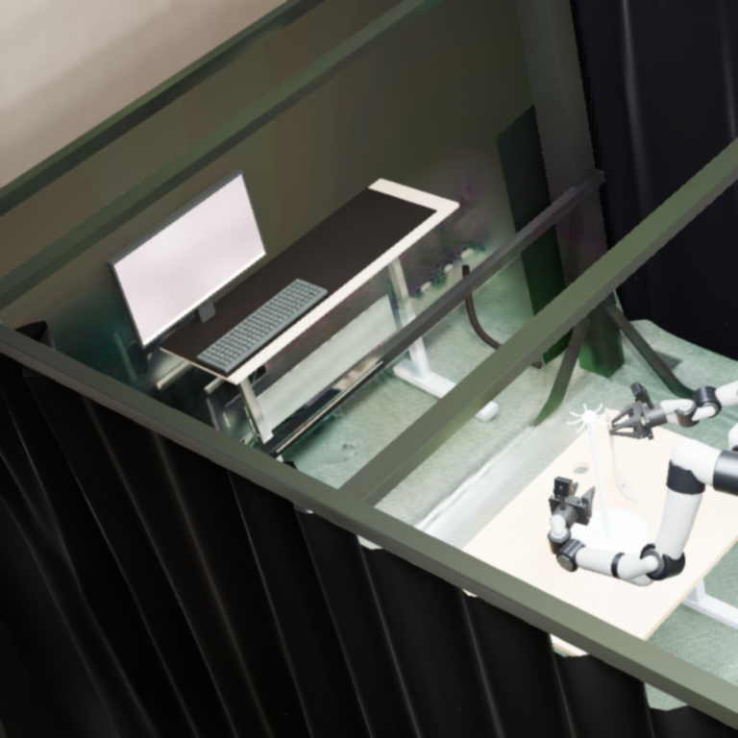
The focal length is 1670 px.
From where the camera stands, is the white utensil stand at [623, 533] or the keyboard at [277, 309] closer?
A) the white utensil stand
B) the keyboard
A)
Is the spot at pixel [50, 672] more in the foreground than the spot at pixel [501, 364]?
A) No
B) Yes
A)
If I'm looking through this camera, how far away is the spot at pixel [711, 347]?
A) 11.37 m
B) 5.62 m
B)
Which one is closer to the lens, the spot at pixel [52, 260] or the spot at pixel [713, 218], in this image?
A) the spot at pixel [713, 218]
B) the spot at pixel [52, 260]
B)
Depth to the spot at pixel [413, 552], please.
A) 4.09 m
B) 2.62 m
B)
